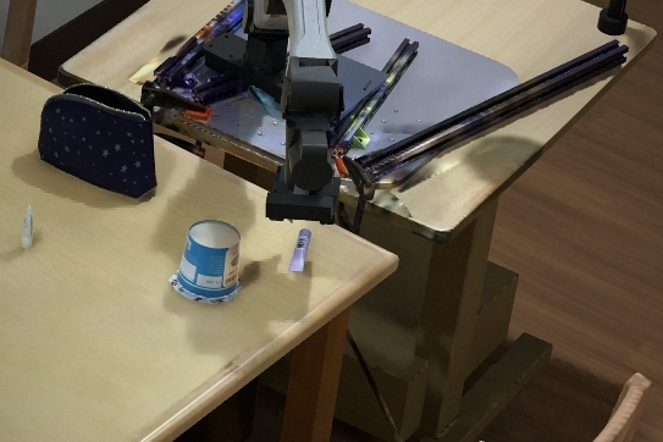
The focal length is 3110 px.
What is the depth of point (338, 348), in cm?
455.4
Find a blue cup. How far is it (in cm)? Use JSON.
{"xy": [202, 282], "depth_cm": 430.8}
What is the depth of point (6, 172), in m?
4.519
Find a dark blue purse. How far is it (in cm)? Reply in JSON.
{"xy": [111, 121], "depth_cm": 446.7}
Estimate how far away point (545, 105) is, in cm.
490.6
